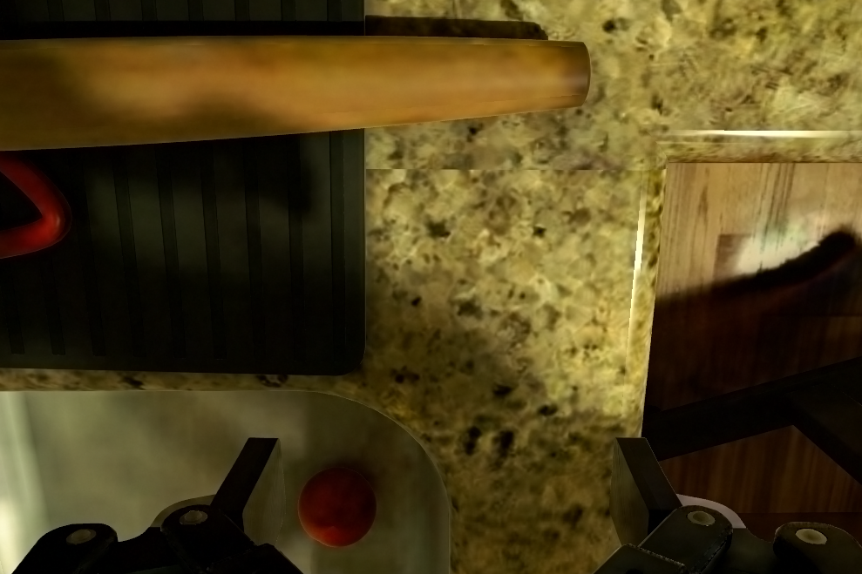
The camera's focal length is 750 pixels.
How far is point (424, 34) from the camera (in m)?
0.327
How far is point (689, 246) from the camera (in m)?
1.288
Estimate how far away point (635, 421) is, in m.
0.394
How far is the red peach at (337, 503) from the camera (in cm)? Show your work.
True span ≈ 6.5 cm
Edge pixels: (337, 466), (337, 546)
Span in pixels = 546 − 466 = 80 px
Depth = focal length × true span / span in pixels = 750 × 6.5 / 80 = 60.9 cm
